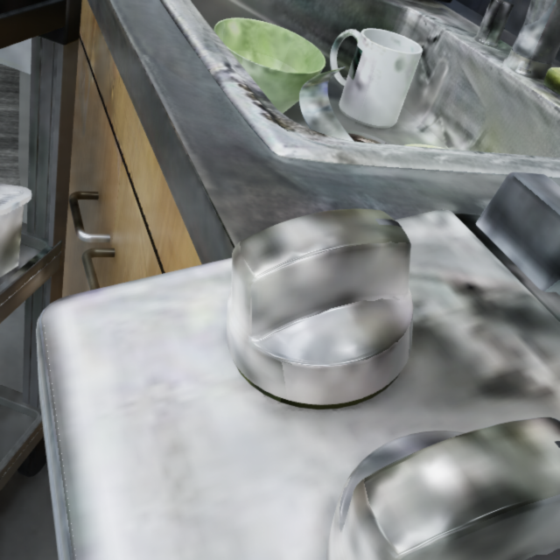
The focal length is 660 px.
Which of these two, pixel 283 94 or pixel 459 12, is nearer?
pixel 283 94

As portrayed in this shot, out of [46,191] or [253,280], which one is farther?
[46,191]

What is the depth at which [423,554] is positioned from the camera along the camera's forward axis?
100 mm

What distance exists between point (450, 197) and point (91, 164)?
1.873 ft

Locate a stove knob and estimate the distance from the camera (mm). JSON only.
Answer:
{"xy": [299, 313], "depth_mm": 158}

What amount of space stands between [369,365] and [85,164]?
2.755 ft

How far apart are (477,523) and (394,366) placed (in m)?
0.064

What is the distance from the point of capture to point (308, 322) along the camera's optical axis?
0.517 feet

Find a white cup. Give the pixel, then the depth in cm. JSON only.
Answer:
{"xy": [373, 73], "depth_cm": 82.7}

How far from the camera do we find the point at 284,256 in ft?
0.490

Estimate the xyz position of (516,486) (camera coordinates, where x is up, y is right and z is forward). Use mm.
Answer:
(-33, 37, 104)

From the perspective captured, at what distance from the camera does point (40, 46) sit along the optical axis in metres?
0.738

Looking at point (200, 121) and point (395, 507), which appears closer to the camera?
point (395, 507)

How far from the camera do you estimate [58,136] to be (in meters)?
0.777

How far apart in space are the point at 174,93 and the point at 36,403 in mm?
745

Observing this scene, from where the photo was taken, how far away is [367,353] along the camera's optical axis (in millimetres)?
154

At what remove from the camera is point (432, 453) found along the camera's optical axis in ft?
0.358

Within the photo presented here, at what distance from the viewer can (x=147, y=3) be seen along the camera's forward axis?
2.076ft

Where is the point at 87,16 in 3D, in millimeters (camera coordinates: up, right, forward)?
(351, -257, 874)
